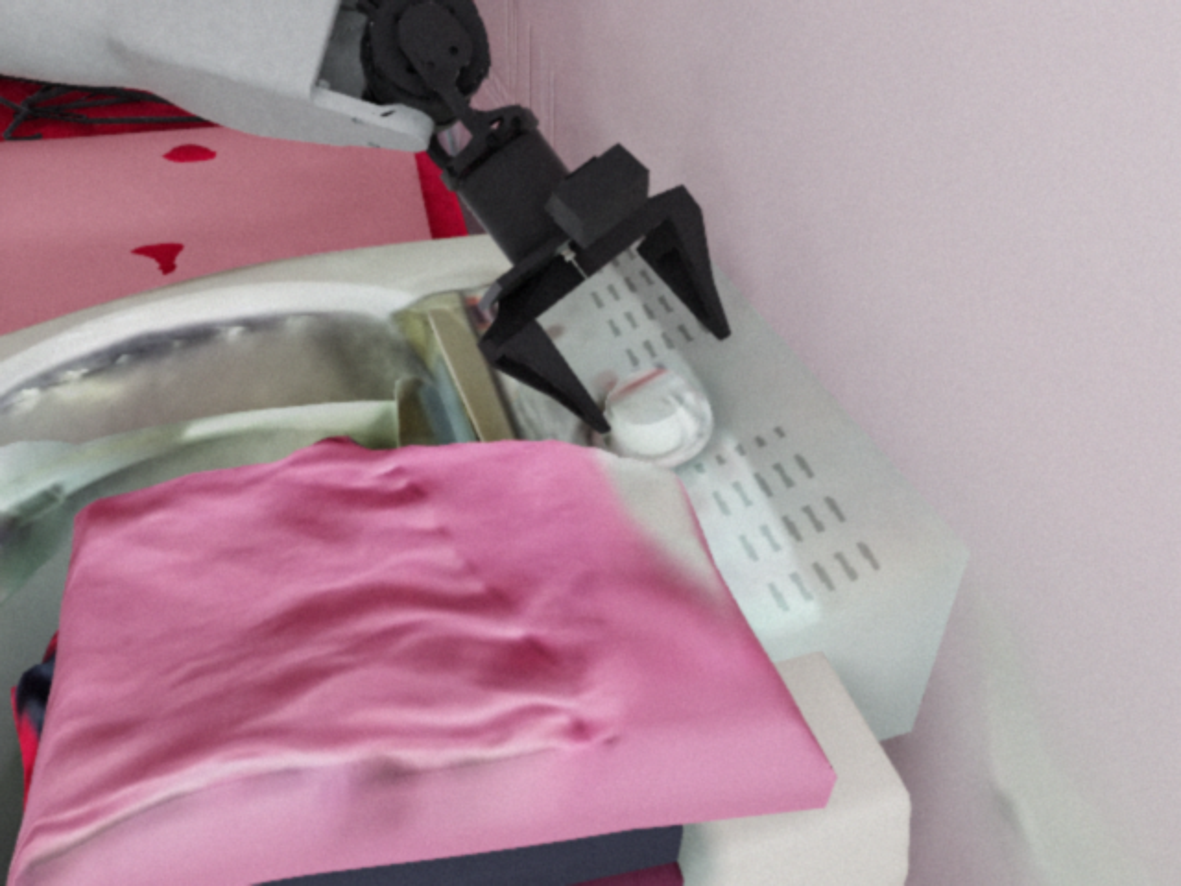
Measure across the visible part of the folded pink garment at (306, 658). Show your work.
Physical size: about 26.8 cm
Opposite edges: (50, 693), (735, 601)
Apparent size = sqrt((735 - 50)^2 + (693 - 601)^2) = 691 px
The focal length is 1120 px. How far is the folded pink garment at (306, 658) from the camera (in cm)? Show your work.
Distance = focal length * physical size / apparent size = 1120 * 26.8 / 691 = 43.4 cm
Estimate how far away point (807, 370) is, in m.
0.666
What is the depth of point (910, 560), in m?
0.554
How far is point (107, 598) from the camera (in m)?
0.470
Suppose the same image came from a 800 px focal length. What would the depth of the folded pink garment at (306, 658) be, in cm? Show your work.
Distance = focal length * physical size / apparent size = 800 * 26.8 / 691 = 31.0 cm
